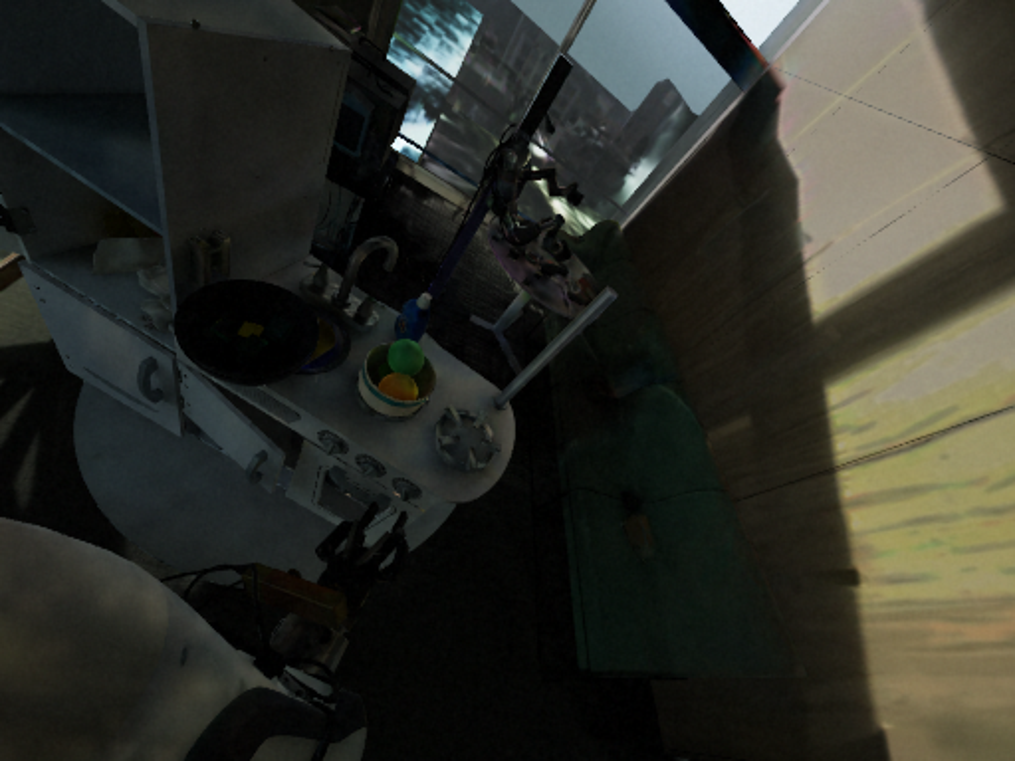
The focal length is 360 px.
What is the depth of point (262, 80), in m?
0.415
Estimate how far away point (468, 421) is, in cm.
73.6
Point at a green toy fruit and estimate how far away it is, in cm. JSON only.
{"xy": [403, 349], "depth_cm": 58.7}
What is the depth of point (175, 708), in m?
0.186
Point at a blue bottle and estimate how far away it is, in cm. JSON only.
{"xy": [409, 320], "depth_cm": 70.3}
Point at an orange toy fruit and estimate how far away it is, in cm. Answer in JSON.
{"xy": [401, 385], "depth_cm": 58.1}
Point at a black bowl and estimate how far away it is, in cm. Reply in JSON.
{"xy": [278, 300], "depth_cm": 57.8}
